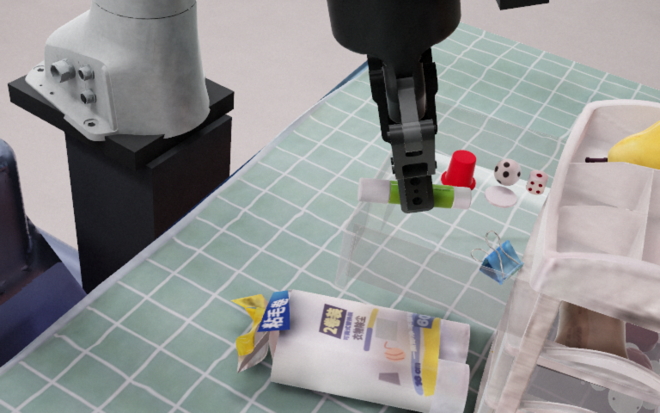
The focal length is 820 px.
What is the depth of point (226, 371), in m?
0.710
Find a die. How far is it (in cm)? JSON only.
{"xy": [535, 180], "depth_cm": 72.2}
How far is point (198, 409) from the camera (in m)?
0.677
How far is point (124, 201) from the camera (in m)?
0.979
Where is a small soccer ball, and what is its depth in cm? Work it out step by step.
Location: (508, 169)
Opposite edges: (493, 172), (521, 172)
Span in pixels = 521 - 493 = 28 px
Real span: about 2.4 cm
Depth = focal length * real span / span in pixels = 820 * 2.4 / 28 = 70.3 cm
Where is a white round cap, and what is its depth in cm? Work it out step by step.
Location: (502, 194)
Opposite edges: (484, 197), (516, 197)
Span in pixels = 516 - 484 = 32 px
Real span: about 2.9 cm
Depth = focal length * real span / span in pixels = 820 * 2.9 / 32 = 74.3 cm
